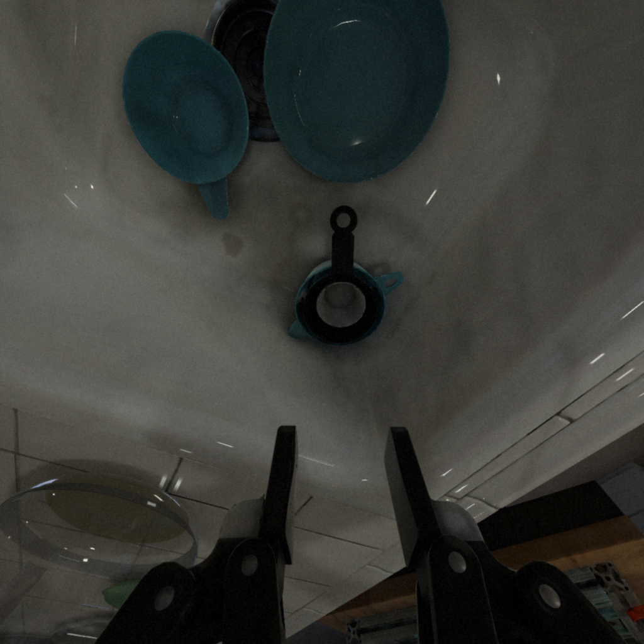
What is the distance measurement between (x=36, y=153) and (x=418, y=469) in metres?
0.38

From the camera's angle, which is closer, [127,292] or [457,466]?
[457,466]

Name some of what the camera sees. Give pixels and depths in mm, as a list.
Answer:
- teal dish (325, 97): 251 mm
- blue cup (160, 87): 238 mm

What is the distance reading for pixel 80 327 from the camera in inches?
8.27

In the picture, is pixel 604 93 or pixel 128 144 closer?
pixel 604 93

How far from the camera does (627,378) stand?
167 mm

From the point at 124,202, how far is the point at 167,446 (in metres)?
0.26

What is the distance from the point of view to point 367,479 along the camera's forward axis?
0.744 ft

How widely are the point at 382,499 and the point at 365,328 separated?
158 millimetres

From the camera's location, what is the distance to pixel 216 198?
26.3cm

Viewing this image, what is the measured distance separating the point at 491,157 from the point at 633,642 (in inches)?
40.81

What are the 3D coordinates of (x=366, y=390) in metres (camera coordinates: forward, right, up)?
(0.290, 0.046, -0.071)

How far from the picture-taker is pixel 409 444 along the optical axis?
0.10m

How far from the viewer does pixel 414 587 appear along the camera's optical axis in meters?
0.52

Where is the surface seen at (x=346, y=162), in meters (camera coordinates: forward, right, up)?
(0.269, 0.023, 0.155)

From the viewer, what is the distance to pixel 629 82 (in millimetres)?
178

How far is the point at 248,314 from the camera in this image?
31.1cm

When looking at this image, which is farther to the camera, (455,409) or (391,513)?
(391,513)
